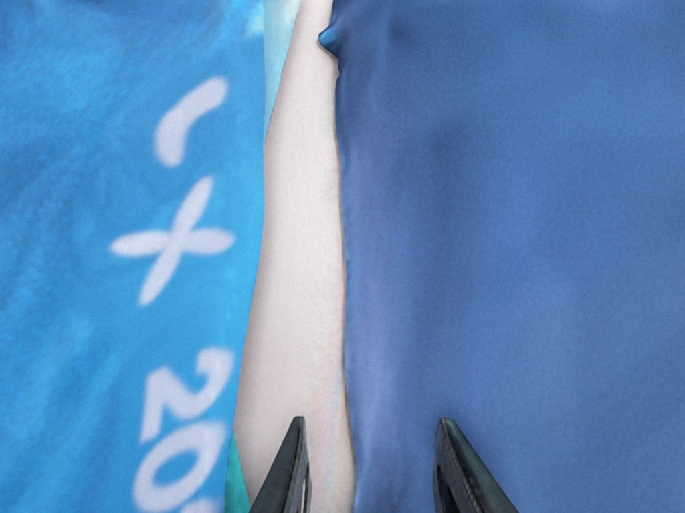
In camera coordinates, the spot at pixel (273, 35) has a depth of 16 cm.
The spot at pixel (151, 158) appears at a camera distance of 12 cm.
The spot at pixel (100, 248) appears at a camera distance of 11 cm.
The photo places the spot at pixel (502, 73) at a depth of 15 cm.
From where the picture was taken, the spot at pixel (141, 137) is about 12 cm away.
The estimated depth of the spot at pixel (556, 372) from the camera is 13 cm.
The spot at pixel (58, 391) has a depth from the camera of 11 cm.
